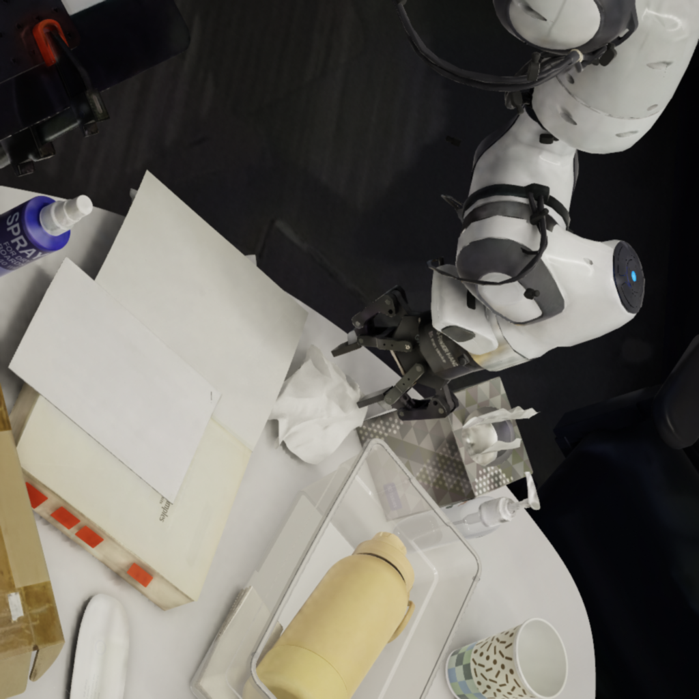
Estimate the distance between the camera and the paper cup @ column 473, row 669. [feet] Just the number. 7
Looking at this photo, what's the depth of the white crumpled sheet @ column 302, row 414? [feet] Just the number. 7
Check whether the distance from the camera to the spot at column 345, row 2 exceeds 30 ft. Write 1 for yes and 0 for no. 0
